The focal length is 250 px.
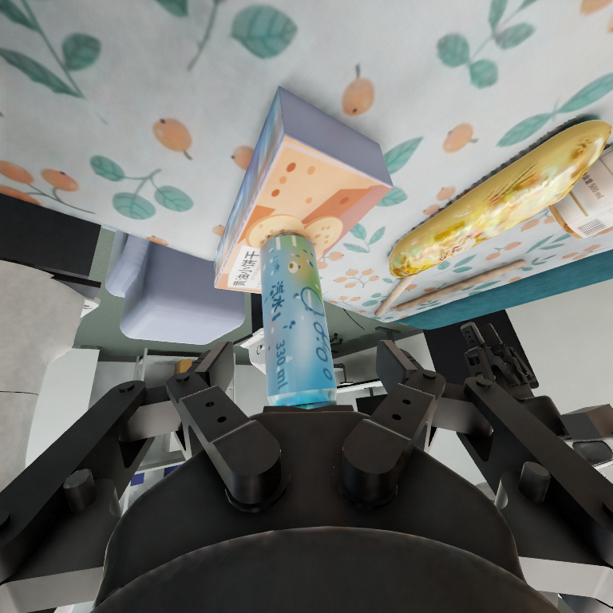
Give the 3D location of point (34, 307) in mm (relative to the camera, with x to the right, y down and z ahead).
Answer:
(-326, 1, 299)

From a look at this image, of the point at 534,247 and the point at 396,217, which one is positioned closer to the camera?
the point at 396,217

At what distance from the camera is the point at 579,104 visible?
0.196 meters

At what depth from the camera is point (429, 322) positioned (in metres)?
0.744

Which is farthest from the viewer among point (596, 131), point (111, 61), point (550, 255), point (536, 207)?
point (550, 255)

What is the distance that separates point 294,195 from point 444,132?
0.138 metres

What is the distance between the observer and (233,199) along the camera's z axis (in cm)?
24.2

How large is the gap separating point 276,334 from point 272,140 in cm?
13.0

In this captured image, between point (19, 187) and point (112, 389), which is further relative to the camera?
point (19, 187)

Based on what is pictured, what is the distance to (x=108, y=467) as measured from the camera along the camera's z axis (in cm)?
7.3

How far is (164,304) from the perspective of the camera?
444mm

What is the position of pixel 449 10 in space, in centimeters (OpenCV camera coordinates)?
(8.0, -16.6, 13.9)

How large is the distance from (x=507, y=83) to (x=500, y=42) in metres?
0.031

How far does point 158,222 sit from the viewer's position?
0.846 feet

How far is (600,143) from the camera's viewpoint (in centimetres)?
19.6

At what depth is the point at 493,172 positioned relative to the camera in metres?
0.248

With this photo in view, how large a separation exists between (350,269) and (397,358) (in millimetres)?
289
